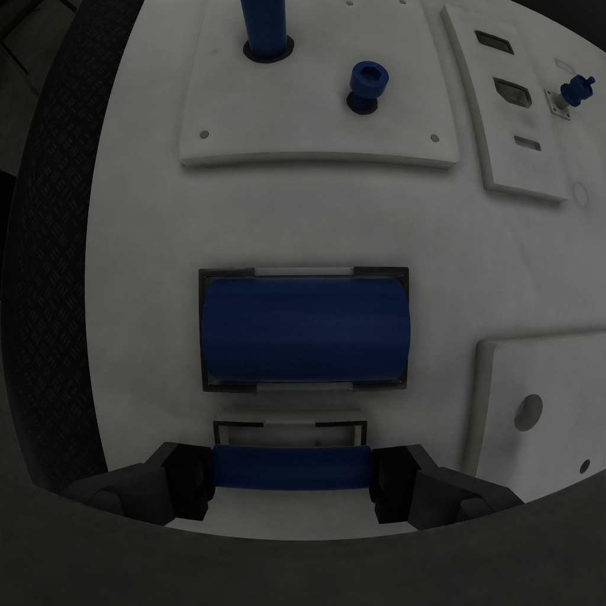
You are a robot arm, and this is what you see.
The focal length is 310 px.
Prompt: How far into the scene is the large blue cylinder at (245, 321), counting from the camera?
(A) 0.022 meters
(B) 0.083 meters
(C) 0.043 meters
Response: (B)

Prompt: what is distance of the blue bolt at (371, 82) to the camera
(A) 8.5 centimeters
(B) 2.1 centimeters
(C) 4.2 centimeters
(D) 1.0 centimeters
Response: (A)

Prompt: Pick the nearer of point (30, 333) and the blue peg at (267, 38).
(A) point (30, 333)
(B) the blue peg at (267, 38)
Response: (B)

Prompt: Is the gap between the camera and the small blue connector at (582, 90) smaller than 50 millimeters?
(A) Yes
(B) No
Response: (B)

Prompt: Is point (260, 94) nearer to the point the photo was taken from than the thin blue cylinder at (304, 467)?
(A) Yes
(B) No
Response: (B)

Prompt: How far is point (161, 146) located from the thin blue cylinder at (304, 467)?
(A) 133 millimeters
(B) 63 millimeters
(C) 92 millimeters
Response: (A)

